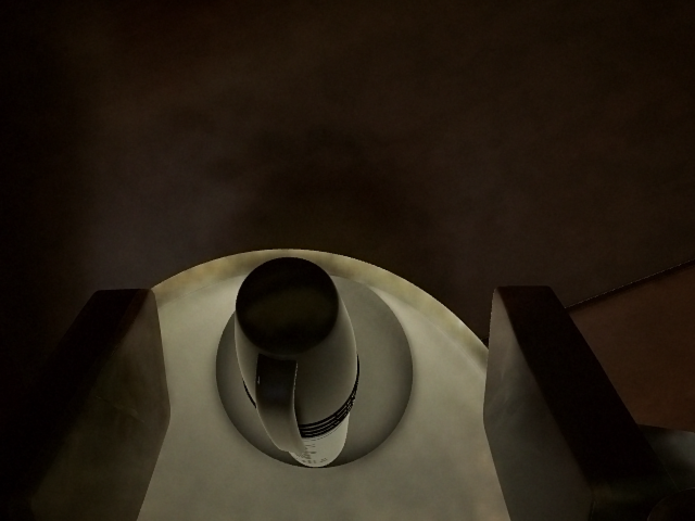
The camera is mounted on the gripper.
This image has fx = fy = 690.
Which horizontal and vertical shift centers the end effector on the surface at (11, 48)?
Move the gripper 9.9 centimetres to the left and 2.3 centimetres up.

Gripper-to-surface at (615, 370) alignment offset, please.
The move is 8.9 centimetres to the right and 7.4 centimetres down.

If the gripper moves 30 centimetres in the direction it points, is it still short of the surface at (11, 48), or not? (Y/N)
N

What's the spacing between the jaw tips and the surface at (175, 173)?
Close to 13.7 centimetres.

